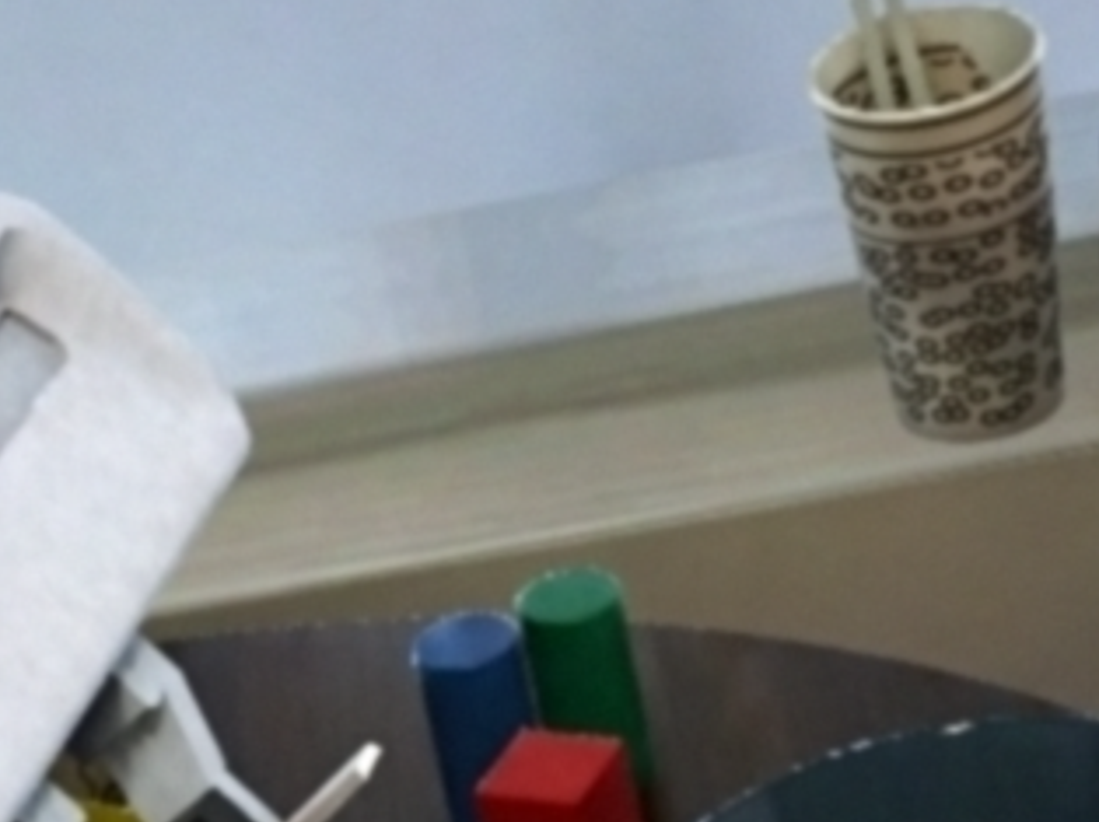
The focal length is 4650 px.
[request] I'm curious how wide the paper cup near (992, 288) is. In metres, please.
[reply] Around 0.08 m
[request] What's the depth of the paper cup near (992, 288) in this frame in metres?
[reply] Around 1.72 m
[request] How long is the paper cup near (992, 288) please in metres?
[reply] Around 0.16 m
